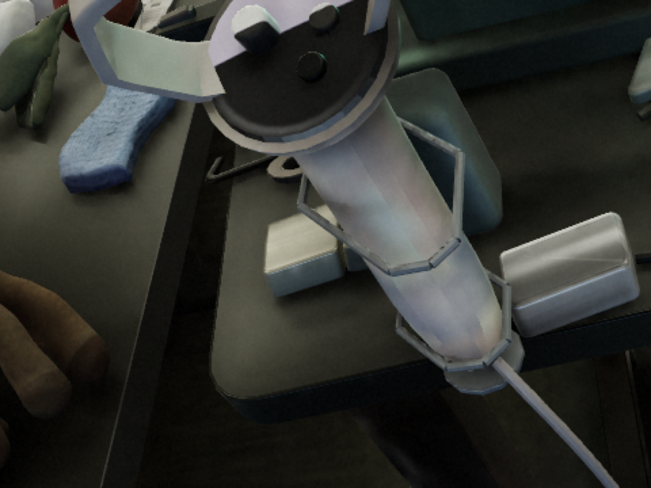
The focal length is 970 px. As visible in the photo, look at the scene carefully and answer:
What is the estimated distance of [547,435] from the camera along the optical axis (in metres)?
1.266

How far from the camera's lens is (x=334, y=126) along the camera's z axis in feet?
0.881

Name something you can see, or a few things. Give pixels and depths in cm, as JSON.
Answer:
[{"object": "plush turnip", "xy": [31, 76], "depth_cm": 81.2}, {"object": "light blue kitchen sponge", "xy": [128, 111], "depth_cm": 74.0}, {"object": "brown plush animal", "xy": [2, 327], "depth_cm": 55.1}]

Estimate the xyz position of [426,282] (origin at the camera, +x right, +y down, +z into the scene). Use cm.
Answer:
(3.1, 1.2, 30.1)

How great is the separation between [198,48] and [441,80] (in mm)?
86

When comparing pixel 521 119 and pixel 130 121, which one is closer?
pixel 521 119

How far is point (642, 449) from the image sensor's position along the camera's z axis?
3.591ft

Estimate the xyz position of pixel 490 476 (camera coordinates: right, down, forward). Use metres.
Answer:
(0.078, 0.111, 0.462)

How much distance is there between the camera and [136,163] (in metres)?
0.723

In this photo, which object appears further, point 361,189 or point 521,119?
point 521,119

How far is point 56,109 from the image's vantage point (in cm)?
83.0

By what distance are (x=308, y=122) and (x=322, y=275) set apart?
4.46 inches

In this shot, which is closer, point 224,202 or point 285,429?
point 285,429

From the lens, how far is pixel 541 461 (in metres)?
1.246

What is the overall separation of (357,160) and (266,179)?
0.152 m

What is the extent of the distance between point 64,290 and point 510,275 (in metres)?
0.416

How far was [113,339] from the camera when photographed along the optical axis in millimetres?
605

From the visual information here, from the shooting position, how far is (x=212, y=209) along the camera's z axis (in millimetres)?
1865
